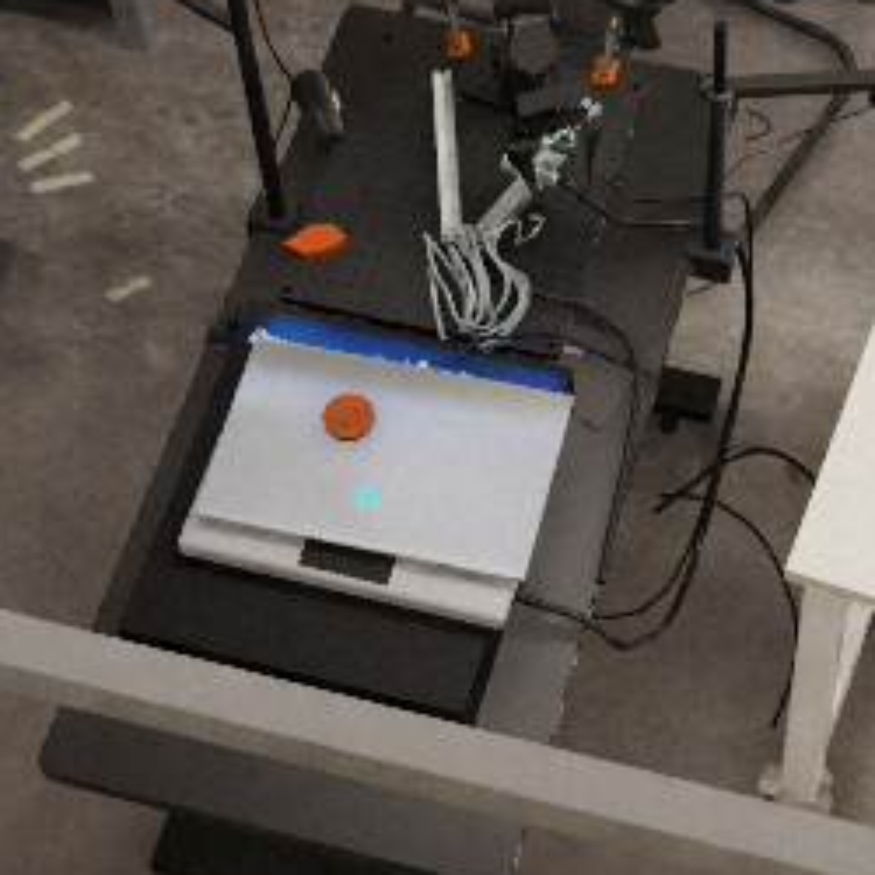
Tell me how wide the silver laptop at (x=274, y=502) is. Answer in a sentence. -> The width of the silver laptop at (x=274, y=502) is about 0.40 m.
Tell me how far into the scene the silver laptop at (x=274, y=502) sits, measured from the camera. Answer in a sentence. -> In camera coordinates, the silver laptop at (x=274, y=502) has a depth of 3.05 m.
